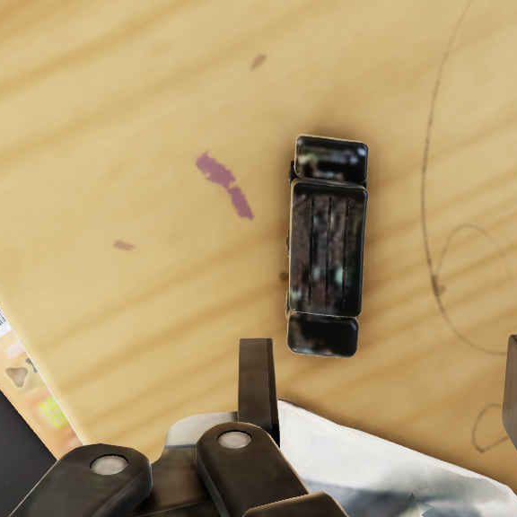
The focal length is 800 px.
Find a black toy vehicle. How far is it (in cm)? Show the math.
Pixel: (315, 297)
Edge pixels: (321, 356), (330, 137)
Apparent size = sqrt((330 - 321)^2 + (356 - 137)^2) = 219 px
Real size: about 6.7 cm
Distance from the camera = focal length * real size / apparent size = 800 * 6.7 / 219 = 24.5 cm
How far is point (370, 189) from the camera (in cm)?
25.8
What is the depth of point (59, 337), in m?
0.27
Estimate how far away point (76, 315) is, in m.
0.27
